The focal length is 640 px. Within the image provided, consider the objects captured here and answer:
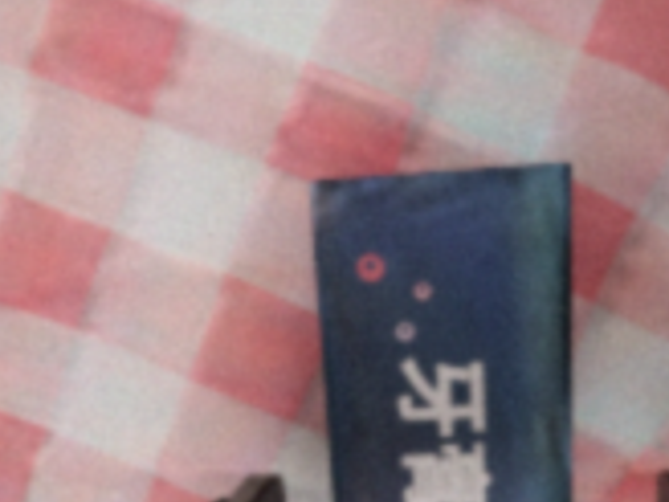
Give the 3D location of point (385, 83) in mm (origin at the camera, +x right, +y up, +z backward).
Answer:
(16, 38, -163)

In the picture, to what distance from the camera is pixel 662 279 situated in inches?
5.89

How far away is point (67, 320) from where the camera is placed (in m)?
0.184

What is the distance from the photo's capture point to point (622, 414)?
15.3 cm

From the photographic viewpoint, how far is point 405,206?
0.126 m

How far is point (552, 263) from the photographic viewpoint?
0.121 metres

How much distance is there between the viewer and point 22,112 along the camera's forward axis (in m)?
0.183

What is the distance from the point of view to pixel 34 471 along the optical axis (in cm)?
18.8

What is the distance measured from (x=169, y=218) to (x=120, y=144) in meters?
0.021

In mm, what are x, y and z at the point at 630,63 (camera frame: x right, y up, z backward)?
(72, 43, -151)

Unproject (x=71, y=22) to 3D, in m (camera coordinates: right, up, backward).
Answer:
(-0.058, 0.050, -0.179)

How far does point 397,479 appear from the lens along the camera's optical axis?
0.129m

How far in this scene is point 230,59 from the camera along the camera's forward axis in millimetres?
171
